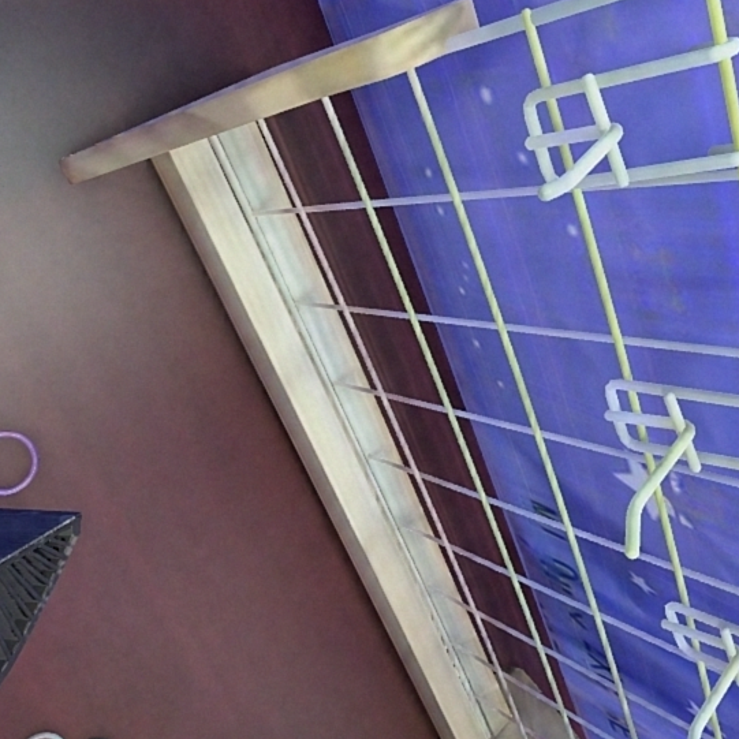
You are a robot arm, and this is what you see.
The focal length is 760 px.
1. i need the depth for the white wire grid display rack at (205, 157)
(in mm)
358 mm
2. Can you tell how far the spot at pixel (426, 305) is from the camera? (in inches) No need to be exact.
19 in
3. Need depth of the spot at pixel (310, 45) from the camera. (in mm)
416 mm
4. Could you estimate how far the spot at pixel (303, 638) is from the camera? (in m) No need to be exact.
0.46 m
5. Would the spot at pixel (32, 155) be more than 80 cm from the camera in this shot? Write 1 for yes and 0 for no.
0
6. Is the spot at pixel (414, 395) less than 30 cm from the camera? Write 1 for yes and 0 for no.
0
